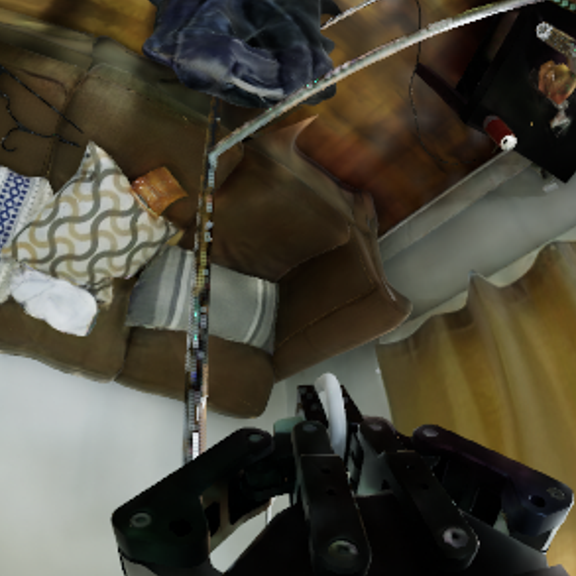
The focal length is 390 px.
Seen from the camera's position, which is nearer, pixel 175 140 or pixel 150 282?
pixel 175 140

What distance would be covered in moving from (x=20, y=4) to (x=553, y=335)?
215.5 centimetres

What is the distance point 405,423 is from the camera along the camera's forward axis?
1.318 metres

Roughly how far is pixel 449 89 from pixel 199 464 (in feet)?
4.660

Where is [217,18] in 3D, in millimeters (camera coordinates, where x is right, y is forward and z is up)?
(-128, 698, 596)

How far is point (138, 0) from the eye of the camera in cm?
104.9

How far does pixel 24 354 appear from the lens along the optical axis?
1207 millimetres

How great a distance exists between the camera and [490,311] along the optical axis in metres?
1.136

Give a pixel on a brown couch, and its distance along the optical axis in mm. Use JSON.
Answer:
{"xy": [266, 230], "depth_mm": 1384}

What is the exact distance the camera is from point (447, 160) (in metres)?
1.709

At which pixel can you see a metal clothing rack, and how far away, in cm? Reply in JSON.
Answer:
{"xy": [201, 293], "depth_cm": 47.2}

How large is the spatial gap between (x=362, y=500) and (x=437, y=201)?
1.978 metres

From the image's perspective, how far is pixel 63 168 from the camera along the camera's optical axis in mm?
1063

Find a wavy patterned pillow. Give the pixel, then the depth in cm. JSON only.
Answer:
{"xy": [95, 207], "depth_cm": 102.2}

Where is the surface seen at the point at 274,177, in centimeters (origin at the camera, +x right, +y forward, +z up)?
(-3.9, 124.6, 36.5)

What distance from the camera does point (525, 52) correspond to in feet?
2.830

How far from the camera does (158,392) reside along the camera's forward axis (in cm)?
151.1

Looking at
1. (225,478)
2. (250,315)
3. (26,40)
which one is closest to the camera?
(225,478)

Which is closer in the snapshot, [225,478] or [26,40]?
[225,478]

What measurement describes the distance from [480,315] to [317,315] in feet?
2.096
